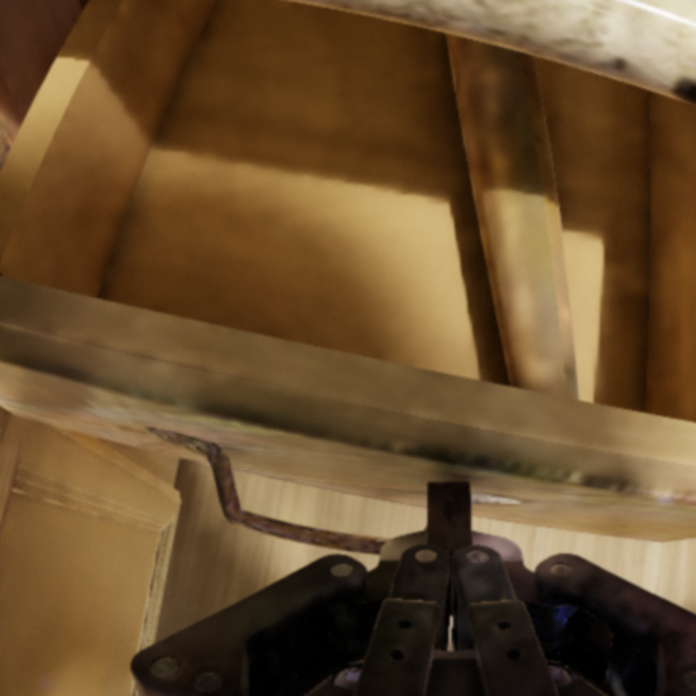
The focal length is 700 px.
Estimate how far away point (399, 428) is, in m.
0.167
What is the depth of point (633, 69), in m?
0.155
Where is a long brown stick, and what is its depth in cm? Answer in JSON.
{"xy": [530, 240], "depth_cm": 26.3}
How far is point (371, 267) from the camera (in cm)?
28.7
